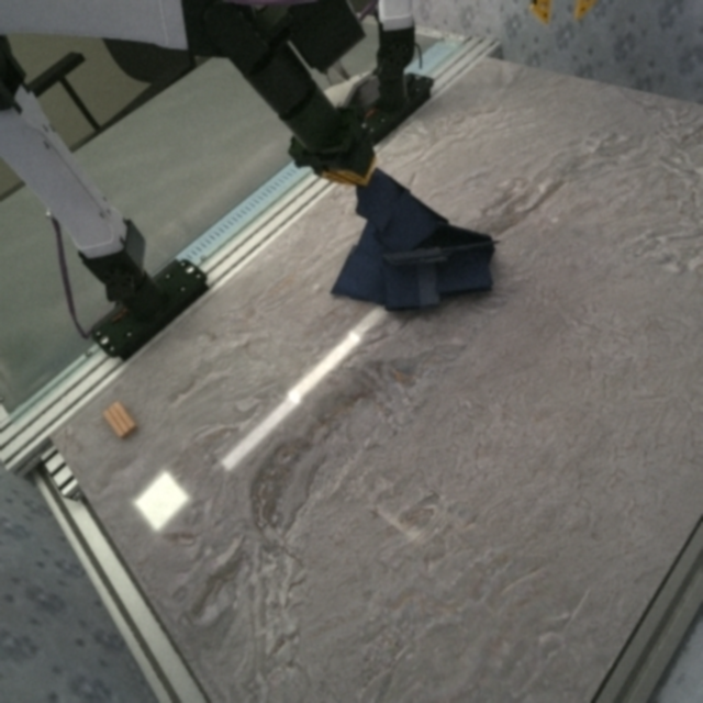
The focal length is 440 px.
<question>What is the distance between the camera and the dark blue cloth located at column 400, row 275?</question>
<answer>63.0 cm</answer>
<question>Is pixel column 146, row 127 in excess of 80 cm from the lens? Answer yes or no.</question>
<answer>yes</answer>
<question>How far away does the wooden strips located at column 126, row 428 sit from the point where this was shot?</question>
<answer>62.5 cm</answer>
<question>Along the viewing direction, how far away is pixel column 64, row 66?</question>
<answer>161.4 cm</answer>
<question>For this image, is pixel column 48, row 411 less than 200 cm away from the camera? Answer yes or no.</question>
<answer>yes</answer>
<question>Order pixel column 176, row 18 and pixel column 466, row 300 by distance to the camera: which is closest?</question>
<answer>pixel column 176, row 18</answer>
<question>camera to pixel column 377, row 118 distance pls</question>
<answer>86.5 cm</answer>
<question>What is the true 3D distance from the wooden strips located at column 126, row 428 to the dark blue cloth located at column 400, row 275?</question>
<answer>44.6 cm</answer>
